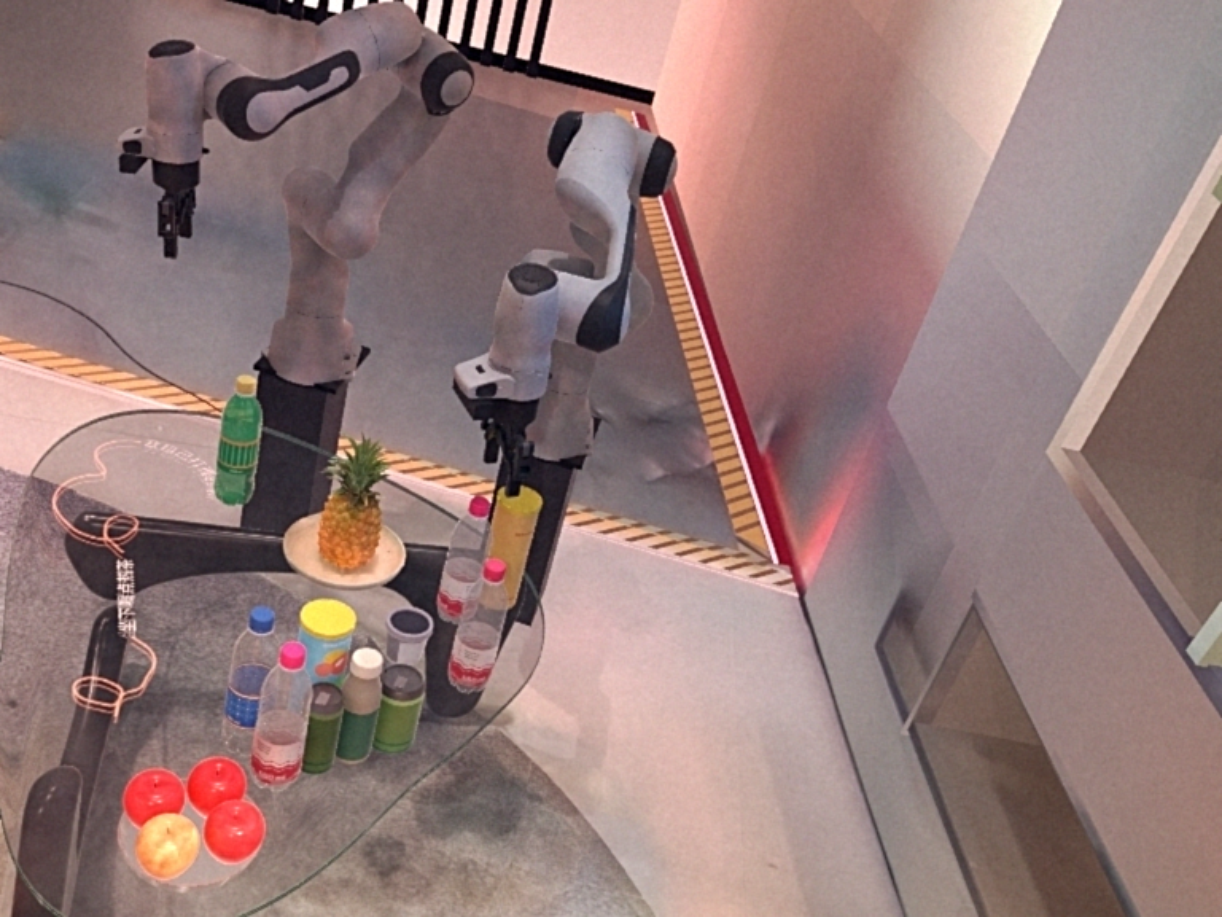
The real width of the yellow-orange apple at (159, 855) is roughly 0.07 m.
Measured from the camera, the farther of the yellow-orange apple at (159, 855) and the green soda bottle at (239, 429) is the green soda bottle.
